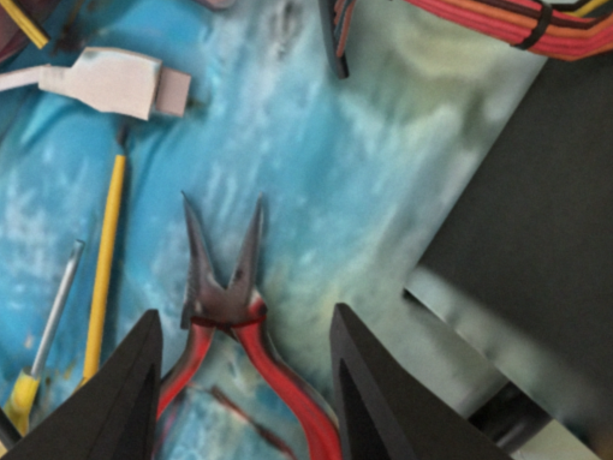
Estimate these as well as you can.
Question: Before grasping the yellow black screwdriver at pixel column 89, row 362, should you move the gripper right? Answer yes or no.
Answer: no

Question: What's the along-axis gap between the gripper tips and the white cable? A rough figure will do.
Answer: 6cm along the approach axis.

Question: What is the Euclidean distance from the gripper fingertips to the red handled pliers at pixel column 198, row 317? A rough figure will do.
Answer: The fingertips are 5cm from the red handled pliers.

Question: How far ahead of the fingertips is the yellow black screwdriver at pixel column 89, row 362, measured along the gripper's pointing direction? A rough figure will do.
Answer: Looks like 2cm.

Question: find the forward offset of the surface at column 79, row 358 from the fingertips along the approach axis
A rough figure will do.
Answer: 3cm along the approach axis.

